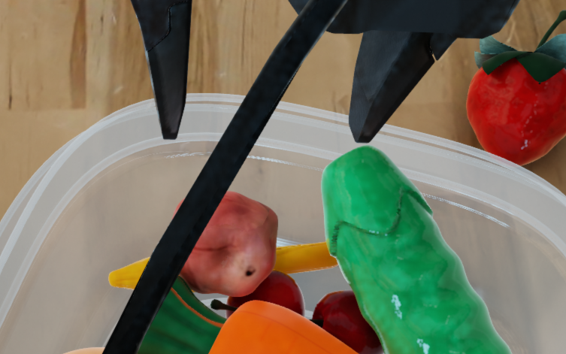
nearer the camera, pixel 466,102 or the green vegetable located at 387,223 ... the green vegetable located at 387,223
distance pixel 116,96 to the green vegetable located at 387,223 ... 5.5 inches
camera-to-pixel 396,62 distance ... 16.9 inches
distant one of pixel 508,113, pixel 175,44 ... pixel 508,113
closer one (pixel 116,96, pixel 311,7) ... pixel 311,7
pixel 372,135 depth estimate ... 17.7 inches
